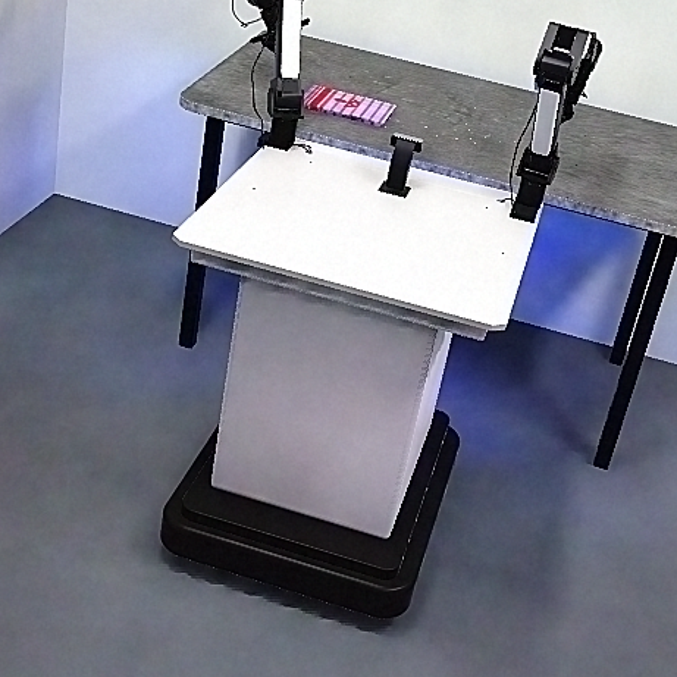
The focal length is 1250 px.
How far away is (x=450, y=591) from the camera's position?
2.85 m

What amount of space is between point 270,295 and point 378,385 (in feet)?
0.93

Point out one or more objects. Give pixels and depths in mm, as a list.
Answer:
- tea towel (360, 110): 3215 mm

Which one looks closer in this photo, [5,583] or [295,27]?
[5,583]

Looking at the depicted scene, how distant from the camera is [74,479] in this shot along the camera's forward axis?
9.735ft

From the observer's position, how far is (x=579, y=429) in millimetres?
3518

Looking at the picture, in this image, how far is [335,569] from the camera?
2660 millimetres

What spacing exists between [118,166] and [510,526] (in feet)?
6.15

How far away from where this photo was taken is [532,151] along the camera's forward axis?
279.4 cm

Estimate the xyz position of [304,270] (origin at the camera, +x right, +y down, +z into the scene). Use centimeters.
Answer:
(-6.5, -12.9, 239.0)

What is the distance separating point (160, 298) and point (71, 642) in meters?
1.43

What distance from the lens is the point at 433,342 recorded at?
2.47m

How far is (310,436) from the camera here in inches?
103.99

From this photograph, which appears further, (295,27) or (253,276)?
(295,27)

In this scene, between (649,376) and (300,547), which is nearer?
(300,547)

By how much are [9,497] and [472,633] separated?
108.1 centimetres

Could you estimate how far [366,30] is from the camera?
3709 millimetres

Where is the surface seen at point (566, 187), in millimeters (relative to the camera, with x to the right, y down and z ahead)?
(556, -369, 3040)
